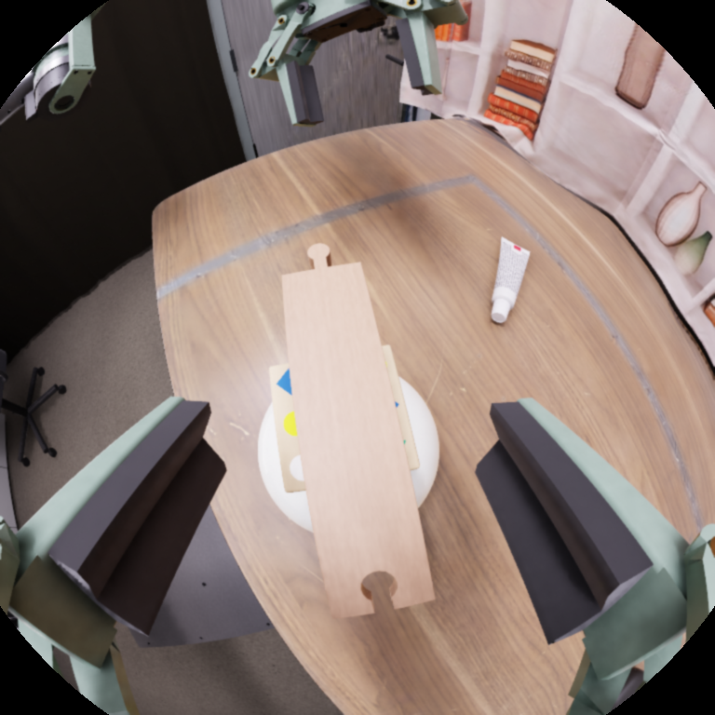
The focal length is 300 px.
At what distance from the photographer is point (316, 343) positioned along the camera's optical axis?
12.3 centimetres

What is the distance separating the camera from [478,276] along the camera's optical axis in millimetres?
297

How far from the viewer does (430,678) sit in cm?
14.6

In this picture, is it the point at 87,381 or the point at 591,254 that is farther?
the point at 87,381

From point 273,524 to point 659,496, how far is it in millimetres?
418

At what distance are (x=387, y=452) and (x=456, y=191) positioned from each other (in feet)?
1.269

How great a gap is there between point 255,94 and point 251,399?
170.1cm

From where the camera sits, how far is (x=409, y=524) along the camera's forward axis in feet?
0.312

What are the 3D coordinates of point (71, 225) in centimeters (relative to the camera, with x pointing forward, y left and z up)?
(99.5, 157.4, 72.4)

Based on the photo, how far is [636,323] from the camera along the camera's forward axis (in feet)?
0.913

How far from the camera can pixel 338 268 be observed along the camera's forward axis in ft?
0.452

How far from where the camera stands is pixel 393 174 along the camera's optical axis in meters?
0.370

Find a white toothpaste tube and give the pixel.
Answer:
(516, 256)

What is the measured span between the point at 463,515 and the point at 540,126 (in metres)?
0.586

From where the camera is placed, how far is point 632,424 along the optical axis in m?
0.228

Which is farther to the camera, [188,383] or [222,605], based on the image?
[222,605]

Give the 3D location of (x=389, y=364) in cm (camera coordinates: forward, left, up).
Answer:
(13.0, -1.4, -0.3)

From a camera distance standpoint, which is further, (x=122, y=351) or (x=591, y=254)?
(x=122, y=351)
